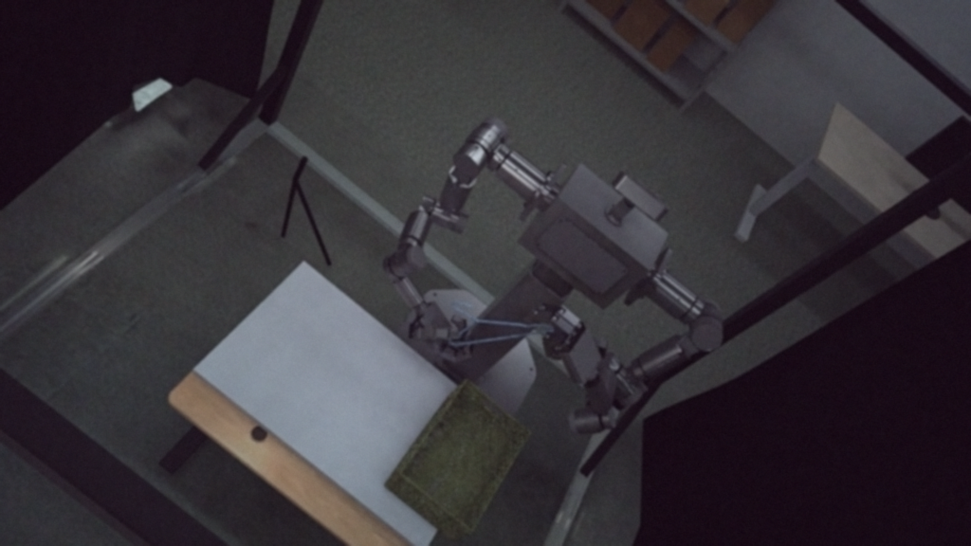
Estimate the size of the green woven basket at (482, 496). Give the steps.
True size ≈ 39.9 cm
Opposite edges: (421, 516), (501, 407)
Size in pixels = √((501 − 421)² + (516 − 407)²) = 135 px
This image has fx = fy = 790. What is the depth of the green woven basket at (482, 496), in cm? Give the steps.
Distance from the camera = focal length × true size / size in pixels = 790 × 39.9 / 135 = 233.5 cm
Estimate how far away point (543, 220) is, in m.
2.141
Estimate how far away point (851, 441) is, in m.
2.461
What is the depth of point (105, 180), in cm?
300.9
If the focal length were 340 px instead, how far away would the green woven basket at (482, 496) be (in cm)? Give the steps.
Distance from the camera = focal length × true size / size in pixels = 340 × 39.9 / 135 = 100.5 cm
